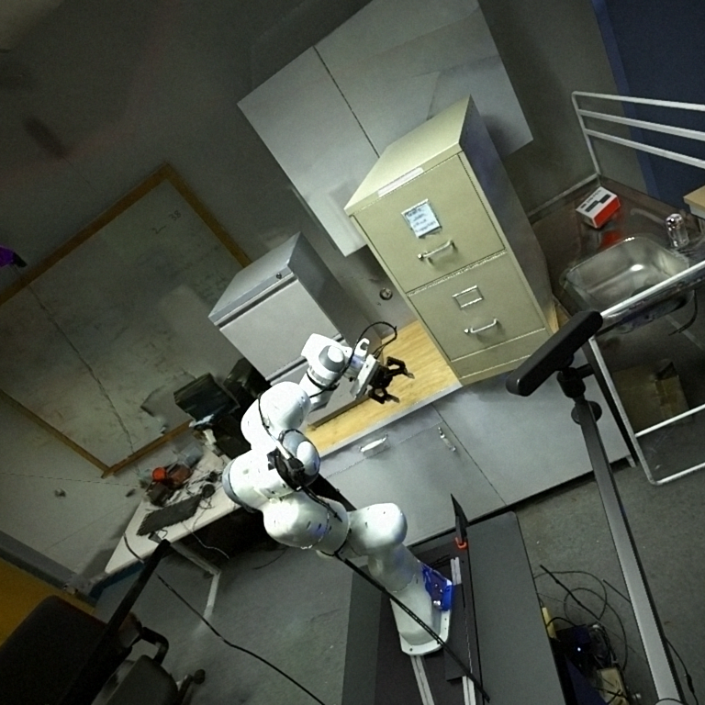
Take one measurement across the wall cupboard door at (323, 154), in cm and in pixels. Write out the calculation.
Actual size ~ 37.9 cm
Endpoints: (290, 179), (362, 128)
Apparent size = sqrt((362 - 290)**2 + (179 - 128)**2) = 88 px
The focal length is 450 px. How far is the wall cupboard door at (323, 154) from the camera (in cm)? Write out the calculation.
Depth = focal length * actual size / apparent size = 450 * 37.9 / 88 = 193.8 cm
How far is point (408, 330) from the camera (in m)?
2.285
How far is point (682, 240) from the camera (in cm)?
160.4
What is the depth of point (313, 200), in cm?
201.3
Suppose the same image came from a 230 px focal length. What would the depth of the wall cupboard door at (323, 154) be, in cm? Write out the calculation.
Depth = focal length * actual size / apparent size = 230 * 37.9 / 88 = 99.1 cm
